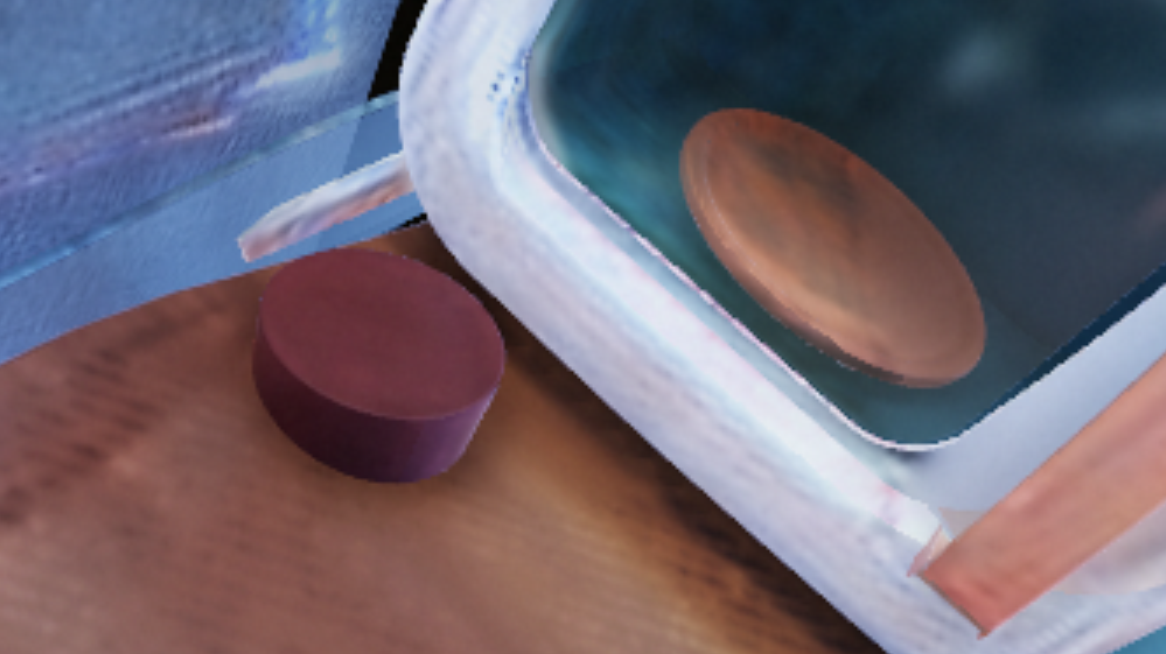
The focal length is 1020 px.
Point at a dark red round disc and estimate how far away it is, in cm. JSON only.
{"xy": [348, 400], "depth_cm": 15.8}
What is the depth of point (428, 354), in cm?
17.0
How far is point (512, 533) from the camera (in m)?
0.180
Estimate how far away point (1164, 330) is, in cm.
15.0
